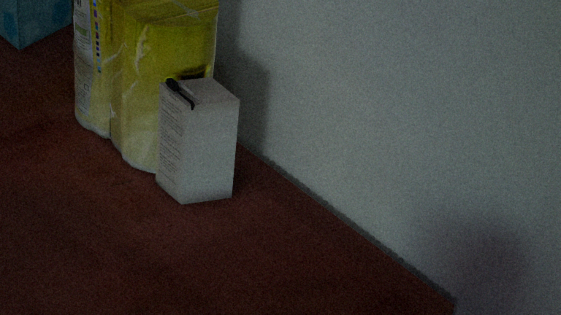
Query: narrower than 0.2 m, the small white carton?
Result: yes
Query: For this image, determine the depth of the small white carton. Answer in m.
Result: 1.68 m
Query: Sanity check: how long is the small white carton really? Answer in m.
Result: 0.16 m
